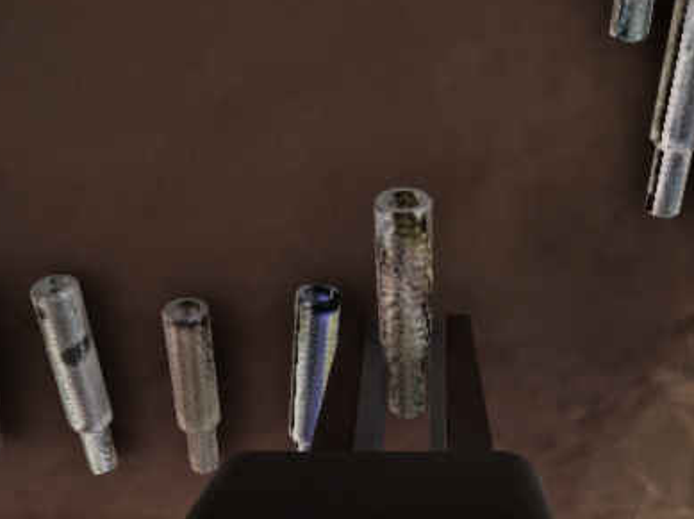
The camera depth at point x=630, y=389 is 169 mm.
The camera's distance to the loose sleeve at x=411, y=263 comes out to 121 mm.
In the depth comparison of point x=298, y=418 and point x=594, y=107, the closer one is point x=594, y=107.
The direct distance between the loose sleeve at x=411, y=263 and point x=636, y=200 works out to 53 mm.
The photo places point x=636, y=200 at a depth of 146 mm.
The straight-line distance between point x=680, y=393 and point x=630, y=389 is 11 mm.
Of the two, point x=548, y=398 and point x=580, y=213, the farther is point x=548, y=398.
